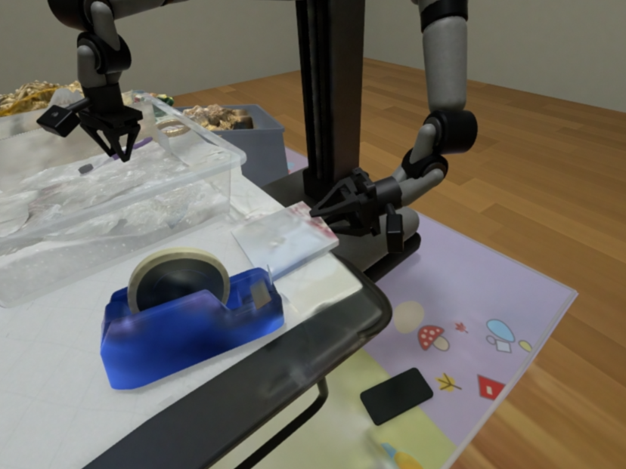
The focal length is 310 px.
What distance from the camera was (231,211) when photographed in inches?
21.19

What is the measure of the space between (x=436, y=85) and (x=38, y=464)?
1.979 ft

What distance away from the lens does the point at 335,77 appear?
67.7 cm

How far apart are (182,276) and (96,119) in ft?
1.460

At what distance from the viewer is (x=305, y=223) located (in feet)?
1.619

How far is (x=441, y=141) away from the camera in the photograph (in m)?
0.440

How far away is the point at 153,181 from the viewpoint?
1.909ft

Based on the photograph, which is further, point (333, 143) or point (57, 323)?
point (333, 143)

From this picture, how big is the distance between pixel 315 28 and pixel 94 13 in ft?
1.267

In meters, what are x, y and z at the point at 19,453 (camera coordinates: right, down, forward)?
(-0.254, 0.190, 0.278)

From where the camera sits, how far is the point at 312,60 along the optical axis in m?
0.677

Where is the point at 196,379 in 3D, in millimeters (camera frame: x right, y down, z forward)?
(-117, 147, 317)

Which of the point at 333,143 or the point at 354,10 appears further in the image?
the point at 333,143

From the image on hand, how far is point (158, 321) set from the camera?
0.281 m

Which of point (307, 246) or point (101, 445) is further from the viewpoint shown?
point (307, 246)

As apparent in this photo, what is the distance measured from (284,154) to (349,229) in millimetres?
780

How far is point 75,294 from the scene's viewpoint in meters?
0.415
